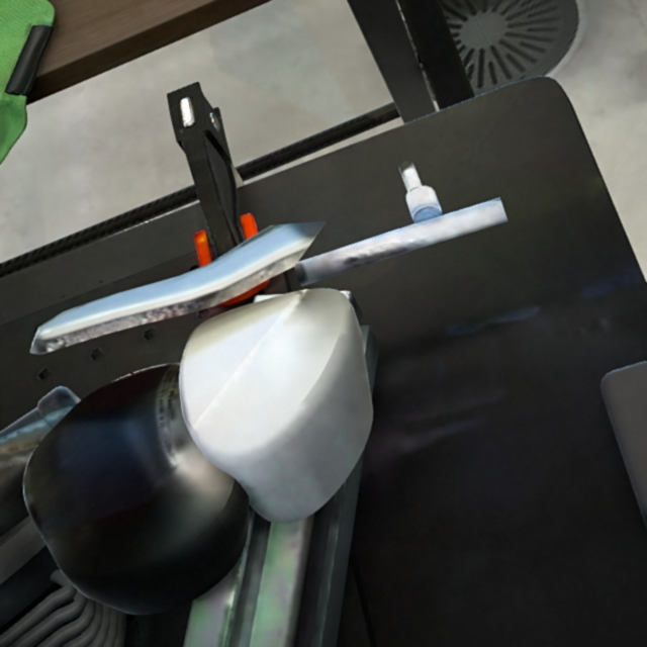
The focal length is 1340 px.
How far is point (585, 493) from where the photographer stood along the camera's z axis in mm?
485

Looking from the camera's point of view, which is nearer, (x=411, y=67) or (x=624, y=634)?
(x=624, y=634)

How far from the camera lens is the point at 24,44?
73.9 cm

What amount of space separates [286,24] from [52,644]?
1363 millimetres

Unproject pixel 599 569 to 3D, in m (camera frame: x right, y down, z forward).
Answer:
(0.096, 0.086, 0.468)

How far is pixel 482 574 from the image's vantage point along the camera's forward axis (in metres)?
0.481

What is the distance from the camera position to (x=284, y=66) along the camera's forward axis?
1713mm

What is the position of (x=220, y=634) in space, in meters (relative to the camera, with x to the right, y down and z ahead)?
(-0.034, 0.102, 0.442)

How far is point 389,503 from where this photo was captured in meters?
0.508

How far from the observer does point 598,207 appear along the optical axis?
21.73 inches

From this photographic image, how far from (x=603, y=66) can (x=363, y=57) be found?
30.5cm

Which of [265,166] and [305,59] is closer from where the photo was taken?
[265,166]

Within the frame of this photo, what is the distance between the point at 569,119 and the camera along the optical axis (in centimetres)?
58.2

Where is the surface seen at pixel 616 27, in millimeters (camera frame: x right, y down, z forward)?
(342, -346, 1569)

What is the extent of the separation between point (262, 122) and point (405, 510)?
1.216 metres

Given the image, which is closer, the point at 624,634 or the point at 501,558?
the point at 624,634

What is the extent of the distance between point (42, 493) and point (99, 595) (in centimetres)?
4.2

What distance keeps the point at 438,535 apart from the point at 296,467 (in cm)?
8.3

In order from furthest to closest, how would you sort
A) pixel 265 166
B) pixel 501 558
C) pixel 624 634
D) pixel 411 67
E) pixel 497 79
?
pixel 497 79 > pixel 265 166 > pixel 411 67 > pixel 501 558 > pixel 624 634

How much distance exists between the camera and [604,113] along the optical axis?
1507 millimetres

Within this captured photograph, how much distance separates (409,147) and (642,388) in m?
0.184

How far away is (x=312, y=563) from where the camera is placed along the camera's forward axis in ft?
1.481

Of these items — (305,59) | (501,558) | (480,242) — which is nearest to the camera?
(501,558)
